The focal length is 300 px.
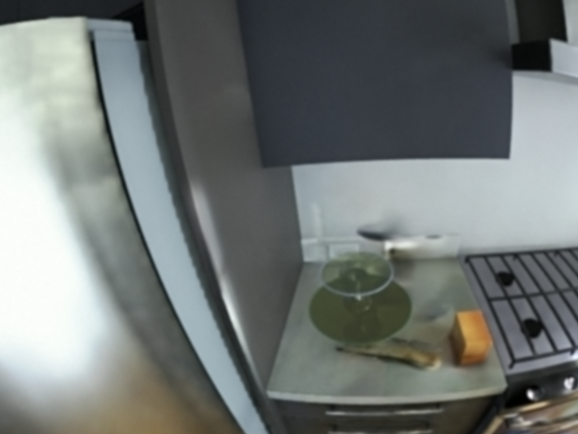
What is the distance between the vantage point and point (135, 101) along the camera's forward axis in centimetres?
36.9

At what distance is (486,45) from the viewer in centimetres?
50.7

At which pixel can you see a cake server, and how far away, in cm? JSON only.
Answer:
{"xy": [432, 349], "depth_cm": 72.2}

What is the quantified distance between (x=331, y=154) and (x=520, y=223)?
926 millimetres

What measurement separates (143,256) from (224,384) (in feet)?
1.325

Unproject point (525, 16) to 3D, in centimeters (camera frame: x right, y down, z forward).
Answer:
(78.6, -68.4, 60.4)

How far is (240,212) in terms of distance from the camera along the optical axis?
24.53 inches

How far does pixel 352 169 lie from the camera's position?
1.058m

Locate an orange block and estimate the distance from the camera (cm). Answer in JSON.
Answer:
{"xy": [465, 335], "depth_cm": 64.0}

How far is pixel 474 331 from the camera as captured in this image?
2.109 ft

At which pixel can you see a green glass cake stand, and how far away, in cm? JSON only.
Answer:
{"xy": [395, 316], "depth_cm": 73.1}

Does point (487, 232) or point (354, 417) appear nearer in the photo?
point (354, 417)

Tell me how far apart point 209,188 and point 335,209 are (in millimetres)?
720

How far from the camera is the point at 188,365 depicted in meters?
0.412

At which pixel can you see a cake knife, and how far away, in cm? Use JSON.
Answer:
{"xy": [406, 362], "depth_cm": 70.4}

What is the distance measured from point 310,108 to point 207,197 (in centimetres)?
34.8

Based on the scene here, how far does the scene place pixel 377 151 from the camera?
686mm

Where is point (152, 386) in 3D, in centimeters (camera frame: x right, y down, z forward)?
(-19.4, 23.7, 34.0)

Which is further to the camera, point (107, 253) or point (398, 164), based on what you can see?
point (398, 164)

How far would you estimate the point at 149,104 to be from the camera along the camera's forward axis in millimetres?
400

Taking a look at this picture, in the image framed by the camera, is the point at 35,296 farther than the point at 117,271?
No
